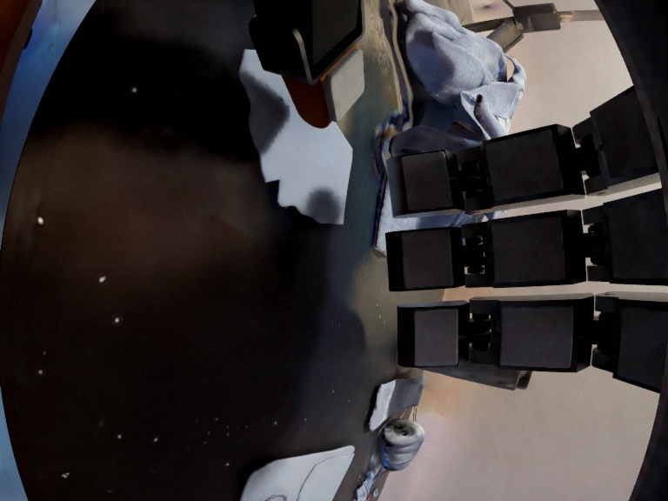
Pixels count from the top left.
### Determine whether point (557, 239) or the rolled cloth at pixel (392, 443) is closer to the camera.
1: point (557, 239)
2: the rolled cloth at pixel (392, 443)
1

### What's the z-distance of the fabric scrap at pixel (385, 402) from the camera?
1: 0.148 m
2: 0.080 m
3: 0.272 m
3

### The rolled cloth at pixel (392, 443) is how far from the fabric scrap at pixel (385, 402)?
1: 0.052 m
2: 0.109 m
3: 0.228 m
1

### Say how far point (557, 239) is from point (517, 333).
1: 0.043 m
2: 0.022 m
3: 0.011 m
1

